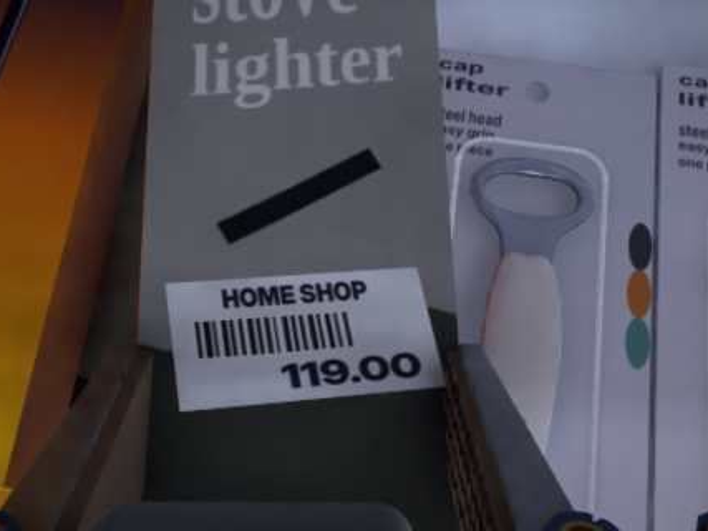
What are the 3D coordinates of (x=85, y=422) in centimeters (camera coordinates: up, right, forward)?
(-2.5, -4.4, 13.3)

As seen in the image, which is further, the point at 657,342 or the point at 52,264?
the point at 657,342

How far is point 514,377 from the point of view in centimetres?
21.2

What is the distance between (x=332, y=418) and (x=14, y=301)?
6.9cm

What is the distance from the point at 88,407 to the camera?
138 millimetres

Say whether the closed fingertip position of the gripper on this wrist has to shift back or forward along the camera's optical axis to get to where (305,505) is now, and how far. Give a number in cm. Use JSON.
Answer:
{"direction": "back", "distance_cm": 10.7}

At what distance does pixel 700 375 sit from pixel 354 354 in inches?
4.30

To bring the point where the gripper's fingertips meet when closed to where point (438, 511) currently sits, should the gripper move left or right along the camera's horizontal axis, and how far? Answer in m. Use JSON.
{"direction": "right", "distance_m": 0.026}

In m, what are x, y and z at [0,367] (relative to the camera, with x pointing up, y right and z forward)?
(-0.020, -0.070, 0.162)

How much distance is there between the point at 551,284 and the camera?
0.221 m

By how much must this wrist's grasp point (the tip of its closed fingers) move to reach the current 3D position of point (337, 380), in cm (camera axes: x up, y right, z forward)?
(0.2, 0.8, -0.9)

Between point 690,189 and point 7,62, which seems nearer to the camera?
point 7,62

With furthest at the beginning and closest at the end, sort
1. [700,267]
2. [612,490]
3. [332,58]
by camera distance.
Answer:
[700,267] > [612,490] > [332,58]

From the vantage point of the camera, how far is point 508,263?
22.3 cm

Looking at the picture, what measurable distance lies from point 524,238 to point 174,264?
0.103 metres

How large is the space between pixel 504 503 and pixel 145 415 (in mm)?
69

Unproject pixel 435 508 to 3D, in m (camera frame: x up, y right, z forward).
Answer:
(-0.044, 0.015, 0.152)

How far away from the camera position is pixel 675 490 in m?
0.210

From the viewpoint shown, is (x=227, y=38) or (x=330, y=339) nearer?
(x=330, y=339)

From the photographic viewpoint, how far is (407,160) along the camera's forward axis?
17.6 centimetres

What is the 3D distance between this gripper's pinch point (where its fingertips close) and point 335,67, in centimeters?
7.0

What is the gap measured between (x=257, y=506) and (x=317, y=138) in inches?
4.93

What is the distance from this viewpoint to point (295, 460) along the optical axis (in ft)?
0.505

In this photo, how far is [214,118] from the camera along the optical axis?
0.178 metres

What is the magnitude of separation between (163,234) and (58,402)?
0.151 ft

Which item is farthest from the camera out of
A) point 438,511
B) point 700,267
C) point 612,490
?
point 700,267

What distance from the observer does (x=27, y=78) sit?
0.604 ft
